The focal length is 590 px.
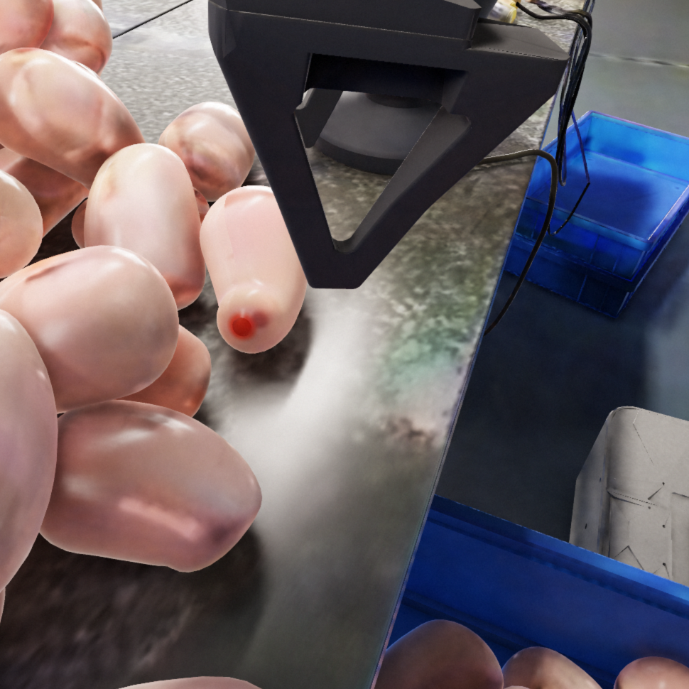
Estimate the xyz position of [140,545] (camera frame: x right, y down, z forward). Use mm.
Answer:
(-81, 80, 242)

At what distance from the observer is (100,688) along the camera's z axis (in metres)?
0.246

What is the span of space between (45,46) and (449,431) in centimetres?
40.0

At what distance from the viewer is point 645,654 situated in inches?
18.54

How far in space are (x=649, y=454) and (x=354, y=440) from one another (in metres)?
0.778

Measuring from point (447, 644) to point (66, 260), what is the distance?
355 mm

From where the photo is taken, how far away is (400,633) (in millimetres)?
547

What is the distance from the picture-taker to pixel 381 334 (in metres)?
0.391

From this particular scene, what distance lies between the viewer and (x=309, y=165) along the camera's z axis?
0.127 m

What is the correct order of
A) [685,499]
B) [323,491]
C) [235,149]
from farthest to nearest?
[685,499]
[235,149]
[323,491]

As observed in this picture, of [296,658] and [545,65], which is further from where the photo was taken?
[296,658]

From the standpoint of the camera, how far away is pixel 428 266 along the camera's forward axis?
1.454 feet

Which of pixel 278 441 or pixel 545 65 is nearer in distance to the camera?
pixel 545 65

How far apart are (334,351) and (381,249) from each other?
22.8 centimetres

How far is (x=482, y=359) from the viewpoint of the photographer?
1.411 meters

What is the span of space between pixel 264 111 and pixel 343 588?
0.224 m

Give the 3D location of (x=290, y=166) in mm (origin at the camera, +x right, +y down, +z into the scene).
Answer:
(-12, -38, 126)

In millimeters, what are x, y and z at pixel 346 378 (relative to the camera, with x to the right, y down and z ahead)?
(1, 20, 364)

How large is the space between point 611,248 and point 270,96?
4.794 feet

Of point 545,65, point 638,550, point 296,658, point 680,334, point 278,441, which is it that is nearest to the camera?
point 545,65

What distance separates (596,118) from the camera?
181.5cm

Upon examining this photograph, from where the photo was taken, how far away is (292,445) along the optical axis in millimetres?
329
